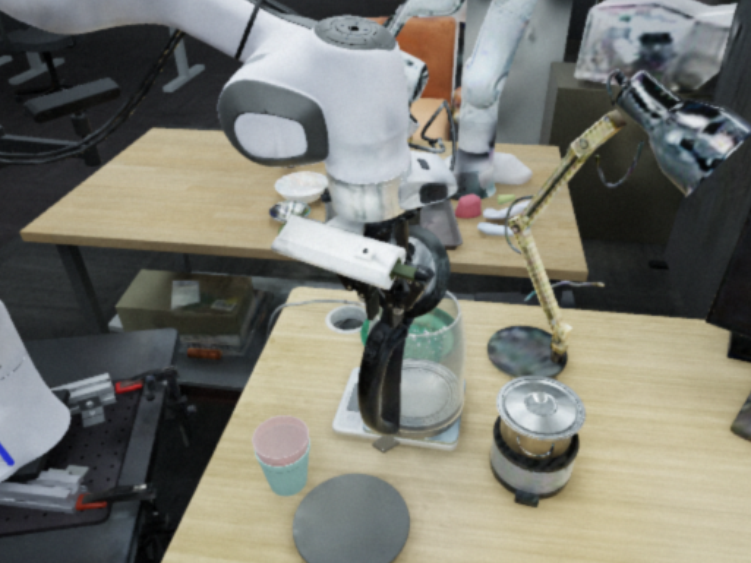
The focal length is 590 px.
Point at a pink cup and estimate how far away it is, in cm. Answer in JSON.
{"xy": [273, 448], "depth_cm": 87.0}
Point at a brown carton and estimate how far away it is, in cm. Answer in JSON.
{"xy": [208, 306], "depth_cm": 204.8}
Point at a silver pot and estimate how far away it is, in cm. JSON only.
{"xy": [513, 439], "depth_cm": 83.0}
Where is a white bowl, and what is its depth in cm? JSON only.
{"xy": [296, 189], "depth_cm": 183.1}
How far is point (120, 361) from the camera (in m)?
1.134
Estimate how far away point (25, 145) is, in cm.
114.9
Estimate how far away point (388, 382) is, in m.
0.857
